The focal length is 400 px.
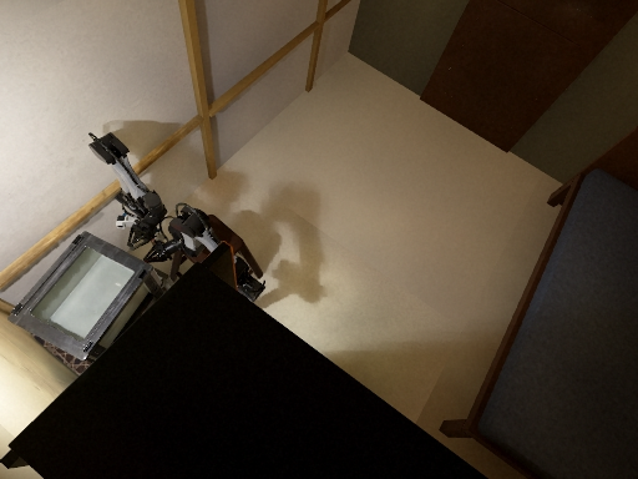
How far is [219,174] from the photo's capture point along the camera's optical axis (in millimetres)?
2595

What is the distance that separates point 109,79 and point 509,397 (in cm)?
212.1

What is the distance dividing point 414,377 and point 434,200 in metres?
1.206

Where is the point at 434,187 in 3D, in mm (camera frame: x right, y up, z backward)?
(814, 365, -2816)

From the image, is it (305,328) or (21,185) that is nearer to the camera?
(21,185)

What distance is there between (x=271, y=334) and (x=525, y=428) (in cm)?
164.4

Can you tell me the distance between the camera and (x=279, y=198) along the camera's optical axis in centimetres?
258.4

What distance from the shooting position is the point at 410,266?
2.518 m

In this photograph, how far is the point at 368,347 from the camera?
7.397ft

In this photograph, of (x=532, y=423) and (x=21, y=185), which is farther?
(x=532, y=423)

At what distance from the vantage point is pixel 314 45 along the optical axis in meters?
2.665

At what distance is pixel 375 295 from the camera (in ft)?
7.869

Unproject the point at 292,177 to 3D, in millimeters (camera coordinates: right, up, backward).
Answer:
(-179, 413, -2669)

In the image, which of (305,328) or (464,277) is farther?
(464,277)

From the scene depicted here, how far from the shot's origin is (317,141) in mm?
2833

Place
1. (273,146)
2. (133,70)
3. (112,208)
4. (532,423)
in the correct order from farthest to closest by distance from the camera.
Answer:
(273,146), (112,208), (532,423), (133,70)

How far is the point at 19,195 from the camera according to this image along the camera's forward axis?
56.83 inches

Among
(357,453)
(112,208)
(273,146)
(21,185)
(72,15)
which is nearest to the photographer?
(357,453)

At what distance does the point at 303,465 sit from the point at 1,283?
1.589m

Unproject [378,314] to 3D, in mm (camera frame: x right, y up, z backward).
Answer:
(348, -444, -2347)

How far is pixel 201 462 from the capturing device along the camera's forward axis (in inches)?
21.62

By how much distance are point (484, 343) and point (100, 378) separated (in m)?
2.255

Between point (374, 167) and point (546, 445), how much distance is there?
6.125 ft
